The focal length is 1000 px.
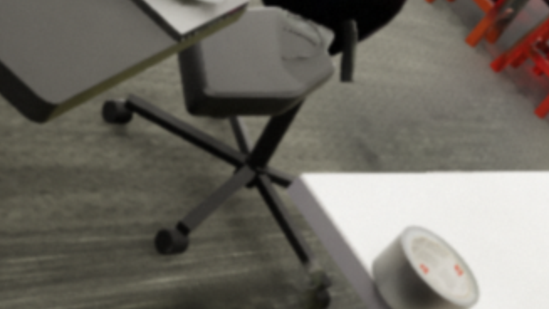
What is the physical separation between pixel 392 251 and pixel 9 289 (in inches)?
37.53

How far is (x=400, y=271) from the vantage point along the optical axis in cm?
96.5

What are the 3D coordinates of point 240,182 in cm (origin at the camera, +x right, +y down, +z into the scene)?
(-7.5, 6.2, 224.3)

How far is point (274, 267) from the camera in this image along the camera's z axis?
7.526ft

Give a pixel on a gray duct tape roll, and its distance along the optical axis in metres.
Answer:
[428, 304], 0.957 metres

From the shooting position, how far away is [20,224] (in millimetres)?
1871

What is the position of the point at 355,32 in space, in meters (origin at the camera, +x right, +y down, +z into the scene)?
(0.184, -0.277, 2.274)

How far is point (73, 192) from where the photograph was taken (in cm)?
203.3

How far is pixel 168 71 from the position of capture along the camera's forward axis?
2.640m

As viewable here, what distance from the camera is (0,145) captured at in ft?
6.554

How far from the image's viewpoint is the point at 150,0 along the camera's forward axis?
108.6cm

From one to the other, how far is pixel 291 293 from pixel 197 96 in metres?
0.755

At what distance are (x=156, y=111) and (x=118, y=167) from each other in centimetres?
16.8

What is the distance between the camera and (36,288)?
5.834 ft
